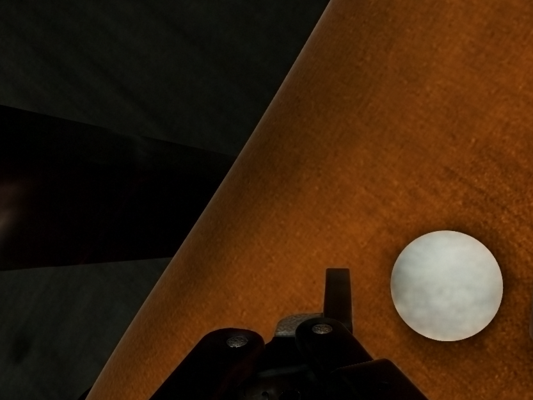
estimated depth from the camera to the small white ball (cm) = 16.2
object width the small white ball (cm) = 3.6
